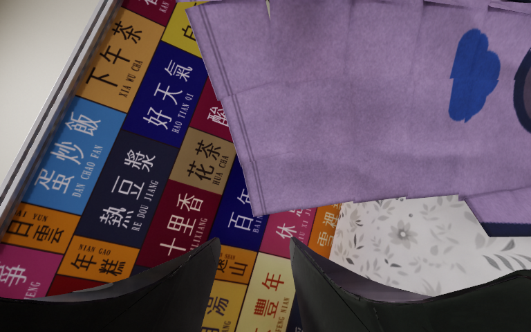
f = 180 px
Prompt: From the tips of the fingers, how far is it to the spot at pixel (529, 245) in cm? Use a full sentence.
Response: Measured at the fingertips, my distance to the spot at pixel (529, 245) is 42.3 centimetres.

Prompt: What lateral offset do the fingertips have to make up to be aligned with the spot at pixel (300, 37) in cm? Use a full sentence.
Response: The sideways correction needed to align the end effector with the spot at pixel (300, 37) is 4.5 centimetres to the right.

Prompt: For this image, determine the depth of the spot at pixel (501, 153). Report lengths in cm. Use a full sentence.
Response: The spot at pixel (501, 153) sits 25.6 centimetres from the camera.

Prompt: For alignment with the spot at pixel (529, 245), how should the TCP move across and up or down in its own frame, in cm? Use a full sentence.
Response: To line the gripper up with the spot at pixel (529, 245) in its own frame, it should move 39.2 centimetres to the right and 13.6 centimetres down.

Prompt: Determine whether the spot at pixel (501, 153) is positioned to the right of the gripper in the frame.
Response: Yes

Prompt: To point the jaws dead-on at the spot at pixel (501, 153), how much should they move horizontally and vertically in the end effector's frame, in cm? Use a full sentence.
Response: In the gripper's frame, pointing the fingers straight at the spot at pixel (501, 153) calls for a shift of 34.4 centimetres to the right and 1.9 centimetres down.

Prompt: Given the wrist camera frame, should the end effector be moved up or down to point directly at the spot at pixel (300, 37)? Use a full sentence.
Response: For pointing at the spot at pixel (300, 37), the required shift in the wrist image is up.

